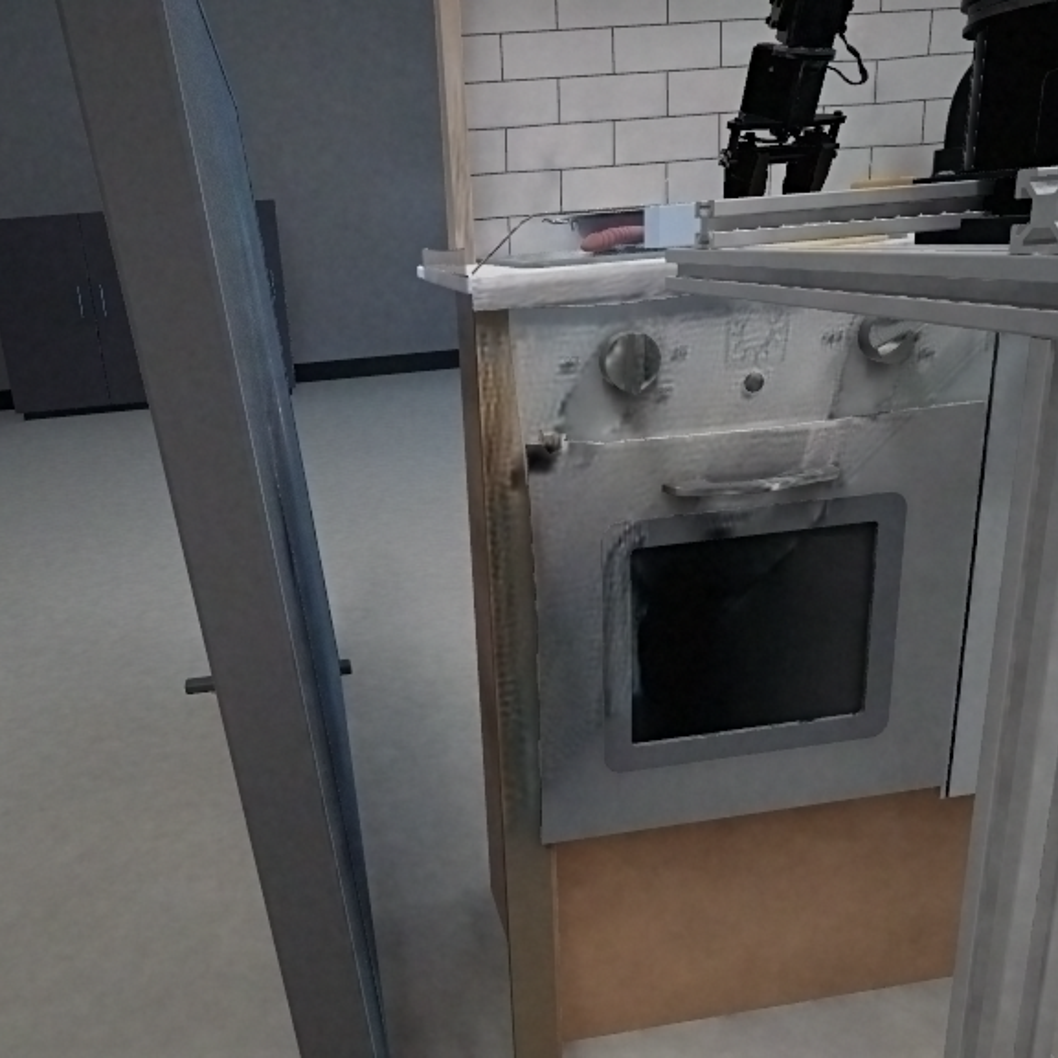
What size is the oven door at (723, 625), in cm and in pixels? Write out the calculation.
Physical size ~ 32.8 cm
Opposite edges: (536, 643), (962, 603)
Apparent size = sqrt((962 - 536)**2 + (643 - 603)**2) = 428 px
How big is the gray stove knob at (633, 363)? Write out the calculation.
Physical size ~ 4.0 cm
Opposite edges: (609, 339), (652, 382)
Apparent size = sqrt((652 - 609)**2 + (382 - 339)**2) = 61 px
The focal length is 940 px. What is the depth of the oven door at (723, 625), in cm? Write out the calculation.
Depth = focal length * physical size / apparent size = 940 * 32.8 / 428 = 72.0 cm
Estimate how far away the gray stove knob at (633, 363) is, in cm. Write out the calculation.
Depth = focal length * physical size / apparent size = 940 * 4.0 / 61 = 61.6 cm
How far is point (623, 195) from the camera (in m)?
0.859
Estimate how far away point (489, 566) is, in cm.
65.6
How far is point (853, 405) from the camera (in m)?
0.656
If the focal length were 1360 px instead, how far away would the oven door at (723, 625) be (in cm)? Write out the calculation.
Depth = focal length * physical size / apparent size = 1360 * 32.8 / 428 = 104.2 cm
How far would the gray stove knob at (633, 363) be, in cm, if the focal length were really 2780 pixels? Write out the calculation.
Depth = focal length * physical size / apparent size = 2780 * 4.0 / 61 = 182.3 cm
